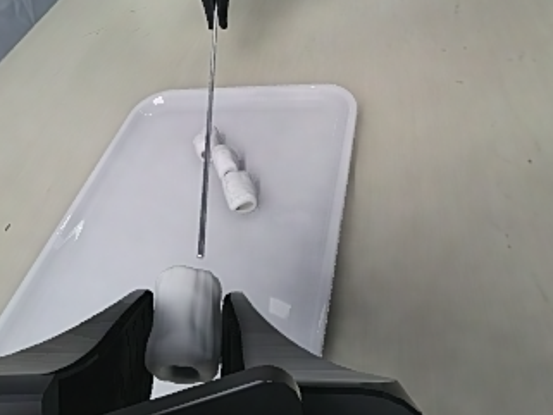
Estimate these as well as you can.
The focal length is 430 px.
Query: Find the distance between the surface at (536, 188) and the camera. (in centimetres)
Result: About 25.0 centimetres
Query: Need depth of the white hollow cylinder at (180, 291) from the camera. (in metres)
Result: About 0.111 metres
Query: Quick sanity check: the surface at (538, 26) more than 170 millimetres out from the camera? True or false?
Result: True
